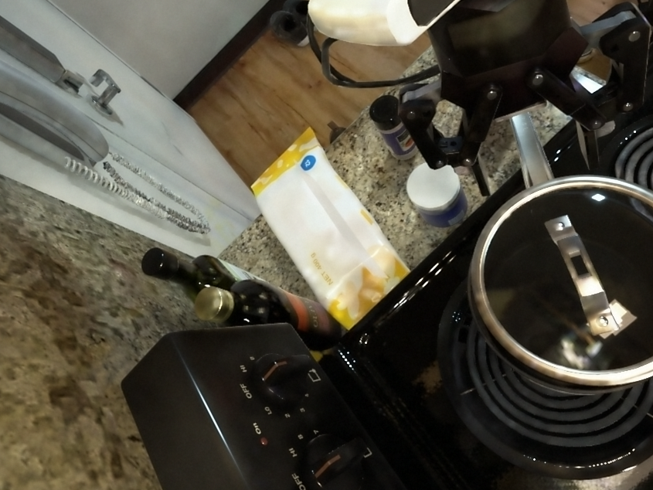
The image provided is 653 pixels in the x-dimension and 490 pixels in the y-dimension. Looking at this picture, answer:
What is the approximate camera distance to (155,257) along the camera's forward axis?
475 millimetres

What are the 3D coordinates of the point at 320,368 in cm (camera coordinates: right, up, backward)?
(-0.6, -11.3, -42.8)

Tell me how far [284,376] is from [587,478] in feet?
1.06

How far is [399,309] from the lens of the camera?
57.8cm

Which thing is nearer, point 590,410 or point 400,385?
point 590,410

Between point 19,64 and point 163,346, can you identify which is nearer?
point 163,346

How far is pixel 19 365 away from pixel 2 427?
0.05 meters

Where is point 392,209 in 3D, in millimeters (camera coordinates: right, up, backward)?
(99, 53, -685)

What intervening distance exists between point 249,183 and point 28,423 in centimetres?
169.4

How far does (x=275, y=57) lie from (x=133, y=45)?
2.019 feet

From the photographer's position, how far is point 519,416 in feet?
1.58

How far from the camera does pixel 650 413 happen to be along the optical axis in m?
0.45

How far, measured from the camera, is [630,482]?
1.444 ft

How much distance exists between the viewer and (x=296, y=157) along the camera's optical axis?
2.414 ft

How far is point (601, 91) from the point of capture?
0.29 metres

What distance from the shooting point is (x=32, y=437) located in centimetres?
28.5

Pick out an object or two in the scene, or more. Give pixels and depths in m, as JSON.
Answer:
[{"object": "phone cord", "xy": [115, 188], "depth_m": 0.670}, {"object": "white plastic bag", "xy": [357, 248], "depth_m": 0.602}, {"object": "glass lid", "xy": [569, 263], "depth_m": 0.362}, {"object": "wall telephone handset", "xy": [63, 119], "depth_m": 0.590}]

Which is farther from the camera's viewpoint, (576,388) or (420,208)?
(420,208)
